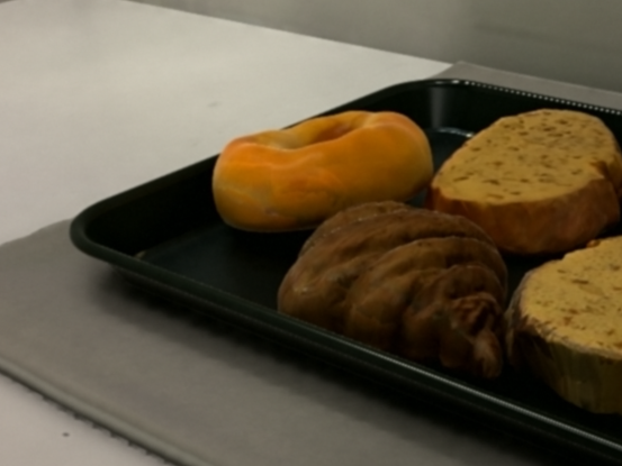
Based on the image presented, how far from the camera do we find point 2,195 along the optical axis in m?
0.623

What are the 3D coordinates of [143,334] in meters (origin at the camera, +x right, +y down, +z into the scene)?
(-0.060, 0.036, 0.471)

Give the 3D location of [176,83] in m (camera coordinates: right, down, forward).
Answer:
(-0.080, -0.088, 0.774)

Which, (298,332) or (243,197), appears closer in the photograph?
(298,332)

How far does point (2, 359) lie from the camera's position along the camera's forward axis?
462 millimetres

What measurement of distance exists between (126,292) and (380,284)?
0.124m

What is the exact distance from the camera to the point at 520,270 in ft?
1.610

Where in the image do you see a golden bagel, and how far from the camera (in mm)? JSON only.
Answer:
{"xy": [342, 175], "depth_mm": 491}

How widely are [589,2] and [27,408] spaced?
1.352 ft

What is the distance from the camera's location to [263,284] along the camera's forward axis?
49.4cm

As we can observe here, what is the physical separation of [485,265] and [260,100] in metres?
0.317

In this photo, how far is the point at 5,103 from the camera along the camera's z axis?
29.82 inches

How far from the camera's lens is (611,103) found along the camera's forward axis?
67.3cm

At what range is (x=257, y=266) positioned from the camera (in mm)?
509

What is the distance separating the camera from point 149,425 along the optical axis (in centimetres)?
41.3

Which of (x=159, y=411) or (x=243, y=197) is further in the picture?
(x=243, y=197)

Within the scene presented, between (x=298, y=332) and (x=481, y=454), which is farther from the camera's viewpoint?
(x=298, y=332)

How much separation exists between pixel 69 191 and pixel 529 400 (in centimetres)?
29.4
